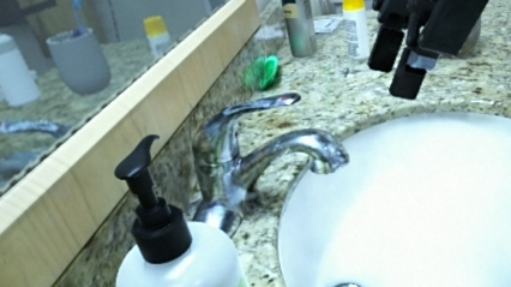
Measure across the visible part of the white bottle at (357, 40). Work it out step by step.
Real span: about 8.4 cm
Edges: (354, 10), (359, 59)
Span in the image = sqrt((359 - 354)^2 + (59 - 10)^2) = 49 px
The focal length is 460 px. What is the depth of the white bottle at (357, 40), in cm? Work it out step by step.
Distance = focal length * real span / span in the image = 460 * 8.4 / 49 = 78.9 cm
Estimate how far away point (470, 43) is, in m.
0.73
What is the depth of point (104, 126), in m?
0.38
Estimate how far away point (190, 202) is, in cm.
50.8
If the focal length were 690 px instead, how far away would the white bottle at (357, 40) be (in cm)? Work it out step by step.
Distance = focal length * real span / span in the image = 690 * 8.4 / 49 = 118.3 cm
